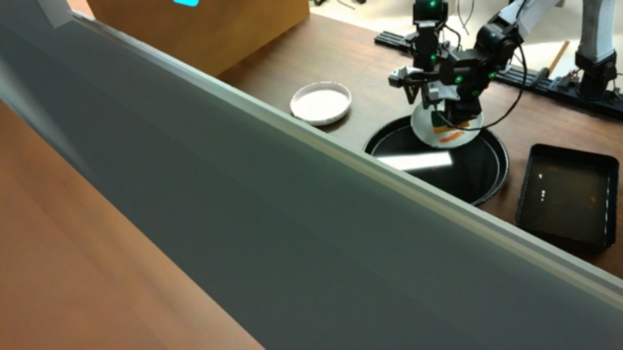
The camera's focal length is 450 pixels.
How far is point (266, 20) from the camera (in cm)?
165.9
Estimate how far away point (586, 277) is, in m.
0.48
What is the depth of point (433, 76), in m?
1.17
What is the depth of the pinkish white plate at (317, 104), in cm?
138.1
